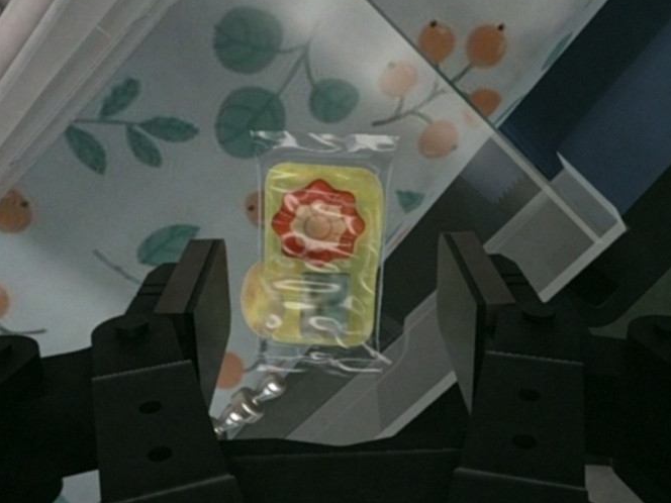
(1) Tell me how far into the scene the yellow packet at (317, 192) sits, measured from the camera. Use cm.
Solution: 19.1 centimeters.
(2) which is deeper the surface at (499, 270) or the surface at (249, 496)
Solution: The surface at (499, 270).
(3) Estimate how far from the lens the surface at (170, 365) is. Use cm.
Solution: 9.4 centimeters.
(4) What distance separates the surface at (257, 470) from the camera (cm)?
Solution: 8.4 centimeters.
